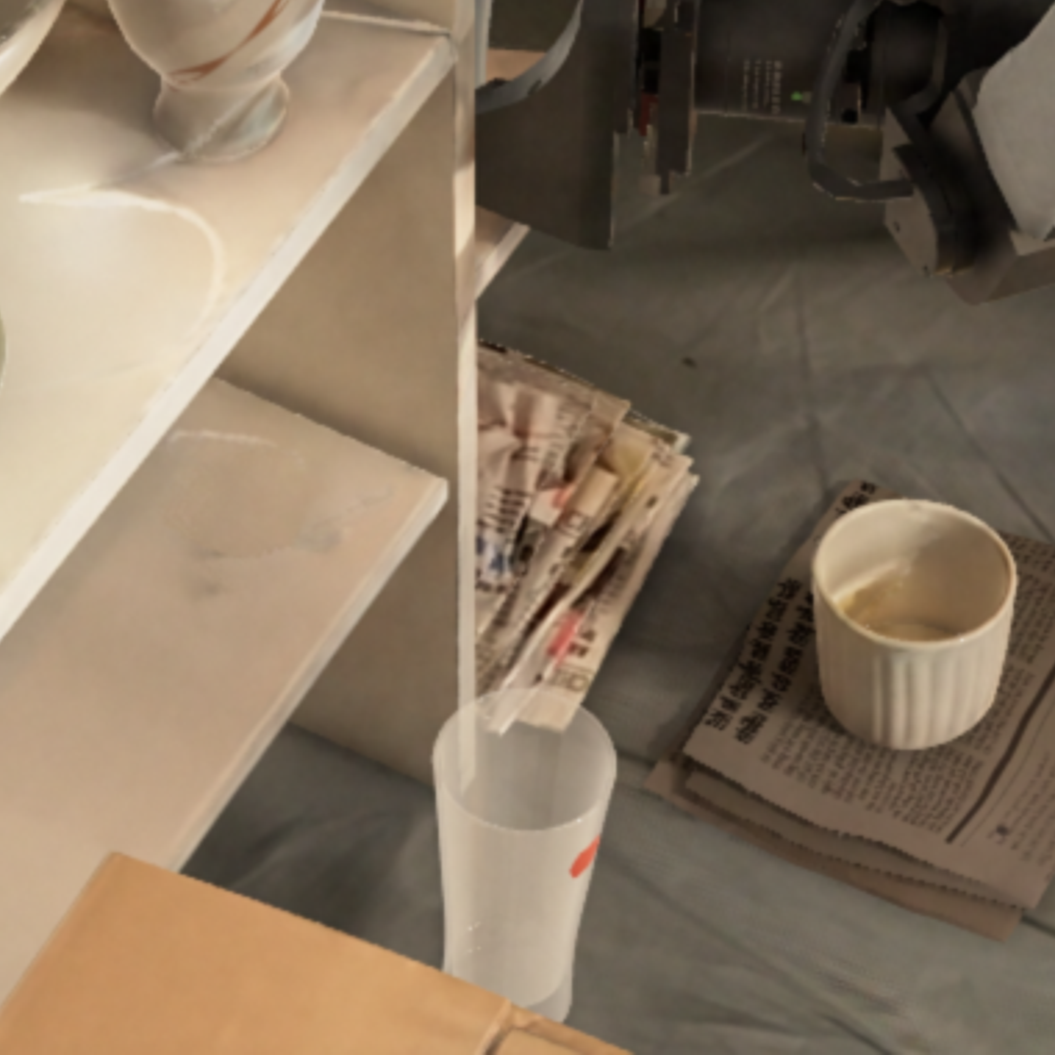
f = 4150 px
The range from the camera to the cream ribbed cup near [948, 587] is 5.2 ft.
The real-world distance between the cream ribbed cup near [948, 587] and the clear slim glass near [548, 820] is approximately 0.7 ft.
